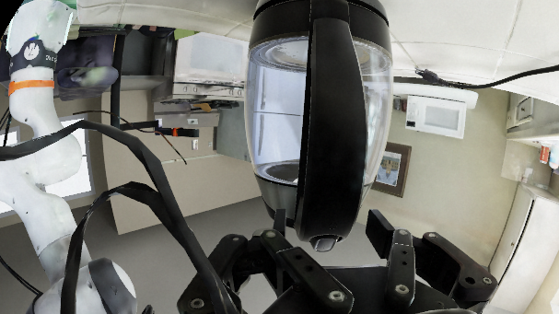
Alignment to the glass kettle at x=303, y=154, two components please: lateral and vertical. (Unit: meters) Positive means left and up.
[0.018, 0.048]
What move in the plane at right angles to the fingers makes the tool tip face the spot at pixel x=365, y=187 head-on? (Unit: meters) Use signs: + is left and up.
[-0.043, 0.013]
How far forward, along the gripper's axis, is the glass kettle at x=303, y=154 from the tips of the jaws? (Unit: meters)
0.012
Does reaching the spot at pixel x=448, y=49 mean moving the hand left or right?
right
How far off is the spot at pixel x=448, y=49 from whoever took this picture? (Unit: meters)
0.218
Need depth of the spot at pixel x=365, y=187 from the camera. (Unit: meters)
0.206
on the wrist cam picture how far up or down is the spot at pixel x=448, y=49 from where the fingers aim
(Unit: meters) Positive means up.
0.193
